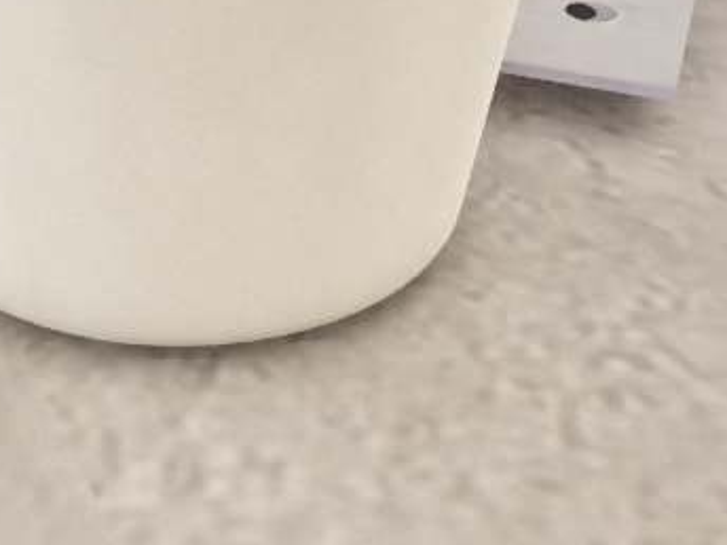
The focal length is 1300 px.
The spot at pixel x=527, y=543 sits 91 millimetres from the camera.
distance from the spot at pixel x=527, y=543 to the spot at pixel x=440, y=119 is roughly 32 millimetres
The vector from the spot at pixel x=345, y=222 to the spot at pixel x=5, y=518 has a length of 34 millimetres.
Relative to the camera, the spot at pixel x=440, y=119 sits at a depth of 101 millimetres.
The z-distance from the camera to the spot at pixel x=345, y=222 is 100 millimetres.
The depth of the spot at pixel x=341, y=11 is 87 millimetres.
